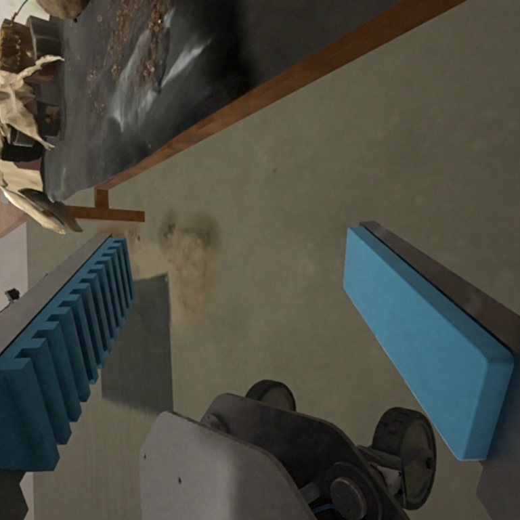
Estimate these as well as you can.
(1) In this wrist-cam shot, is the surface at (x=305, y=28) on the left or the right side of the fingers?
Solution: Right!
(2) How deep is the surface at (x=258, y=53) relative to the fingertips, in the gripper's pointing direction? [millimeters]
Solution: 256 mm forward.
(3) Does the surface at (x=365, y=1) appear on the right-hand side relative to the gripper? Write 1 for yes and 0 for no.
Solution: 1
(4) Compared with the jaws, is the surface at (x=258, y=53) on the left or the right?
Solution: Going by the photo, right.
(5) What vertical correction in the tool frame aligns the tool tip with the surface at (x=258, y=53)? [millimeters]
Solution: It's 76 mm up.
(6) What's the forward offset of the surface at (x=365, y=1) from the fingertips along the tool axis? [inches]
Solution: Close to 7.6 in.
